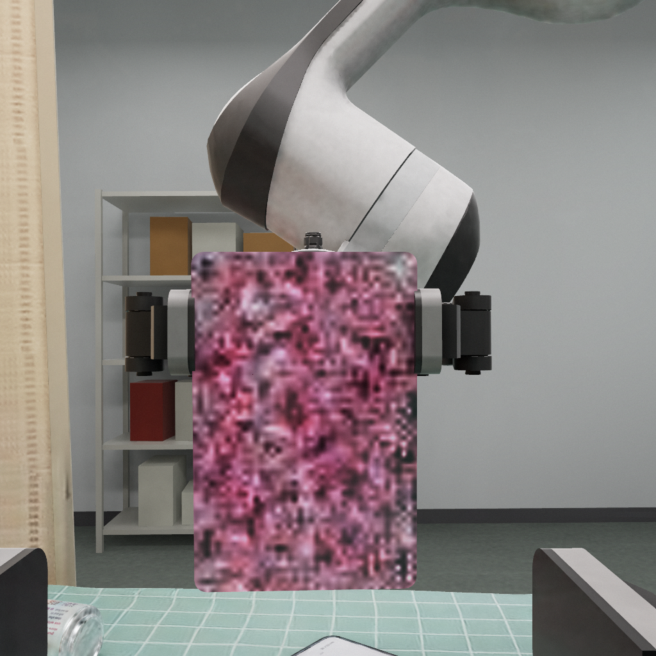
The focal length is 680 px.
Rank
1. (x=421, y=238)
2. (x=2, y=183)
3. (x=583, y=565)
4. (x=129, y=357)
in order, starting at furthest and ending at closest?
(x=2, y=183) → (x=421, y=238) → (x=129, y=357) → (x=583, y=565)

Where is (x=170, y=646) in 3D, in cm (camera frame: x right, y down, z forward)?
(-16.2, 32.6, 69.5)

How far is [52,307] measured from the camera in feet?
3.267

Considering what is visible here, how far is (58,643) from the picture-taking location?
603 millimetres

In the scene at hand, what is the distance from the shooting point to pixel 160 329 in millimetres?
176

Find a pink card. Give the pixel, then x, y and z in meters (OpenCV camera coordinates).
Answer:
[274,483], at (-0.014, 0.040, 0.173)

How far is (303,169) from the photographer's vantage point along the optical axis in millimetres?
394

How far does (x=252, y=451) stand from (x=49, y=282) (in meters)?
0.915

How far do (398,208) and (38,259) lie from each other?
76.0 cm

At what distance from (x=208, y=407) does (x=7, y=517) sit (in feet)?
3.130

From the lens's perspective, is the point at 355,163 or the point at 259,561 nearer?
the point at 259,561

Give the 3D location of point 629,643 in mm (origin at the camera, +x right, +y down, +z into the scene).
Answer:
(33, 34, 74)

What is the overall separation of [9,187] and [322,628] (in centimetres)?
74.1

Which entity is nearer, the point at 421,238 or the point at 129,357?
the point at 129,357

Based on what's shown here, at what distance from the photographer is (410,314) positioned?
0.173m

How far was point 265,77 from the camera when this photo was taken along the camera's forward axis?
40.2 cm

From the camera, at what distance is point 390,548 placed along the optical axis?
0.175 meters

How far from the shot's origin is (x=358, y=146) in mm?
397
